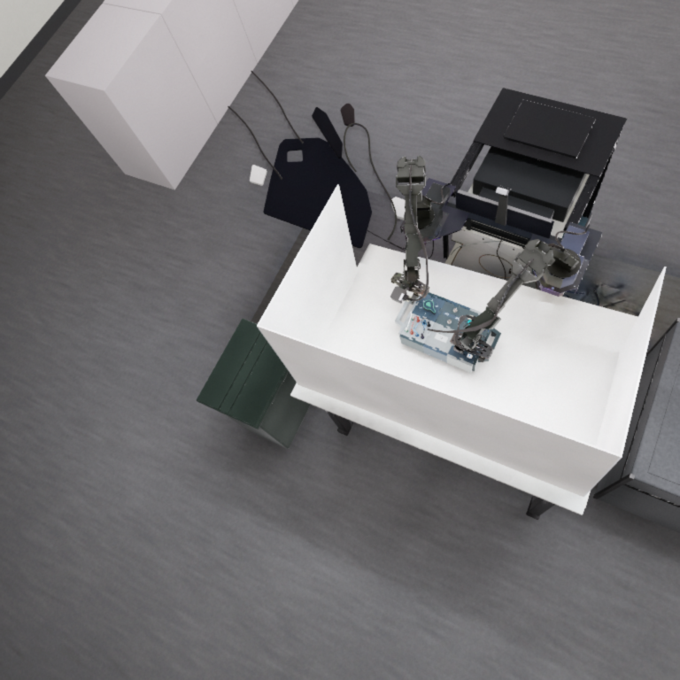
Prompt: I want to know how far the surface at (447, 293) is from the surface at (522, 161). Reply in plain English.
Response: They're about 0.69m apart.

Prompt: For this image, determine the depth of the surface at (522, 161). Reply in plain English.
Response: Depth: 2.43m.

Prompt: Estimate the camera's range to the surface at (600, 155). Reply in plain English.
Response: Around 2.30m.

Prompt: Tell me the distance between the camera and the surface at (464, 160). Reply in plain English.
Response: 2.43m.

Prompt: Guess how far the surface at (591, 161) is from the lens. Reply in plain English.
Response: Its depth is about 2.29m.

Prompt: How far apart, point to point, are the surface at (591, 161) and the surface at (433, 368)? Reply in plain English.
Response: Just about 1.08m.

